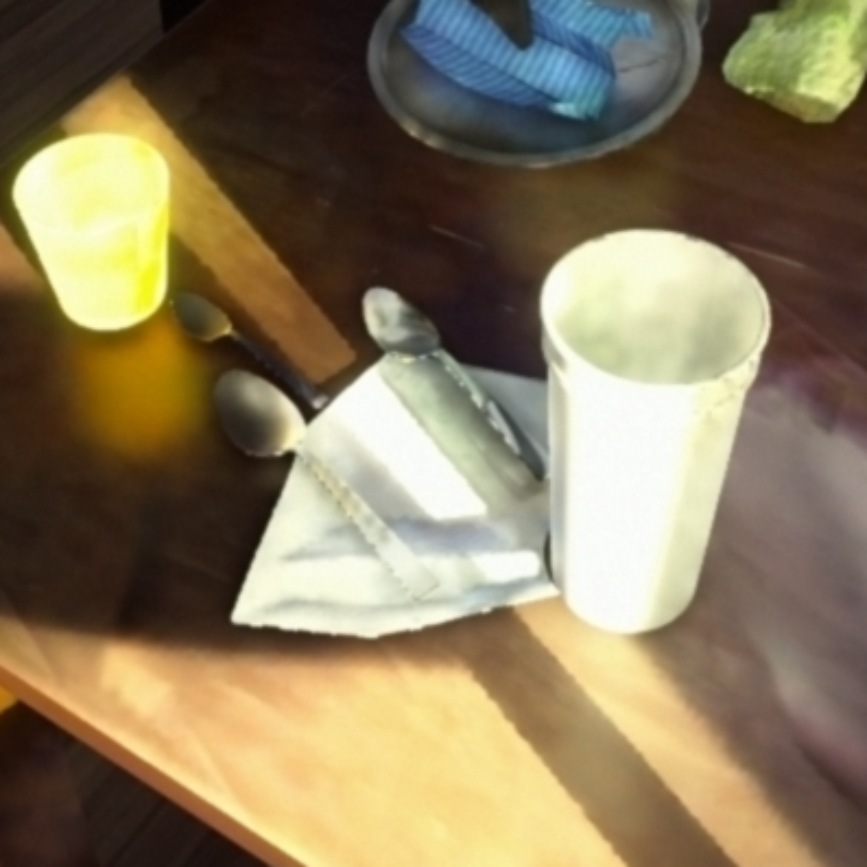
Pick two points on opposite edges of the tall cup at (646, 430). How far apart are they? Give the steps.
Real size ~ 7.6 cm
Endpoints: (550, 430), (735, 430)
Size in the image = 735 - 550 = 185 px
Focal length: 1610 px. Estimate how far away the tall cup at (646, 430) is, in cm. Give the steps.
Depth = focal length * real size / size in the image = 1610 * 7.6 / 185 = 66.1 cm
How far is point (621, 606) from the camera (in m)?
0.73
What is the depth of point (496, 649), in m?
0.74
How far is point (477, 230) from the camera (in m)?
0.95
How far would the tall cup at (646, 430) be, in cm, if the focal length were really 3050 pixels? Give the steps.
Depth = focal length * real size / size in the image = 3050 * 7.6 / 185 = 125.3 cm
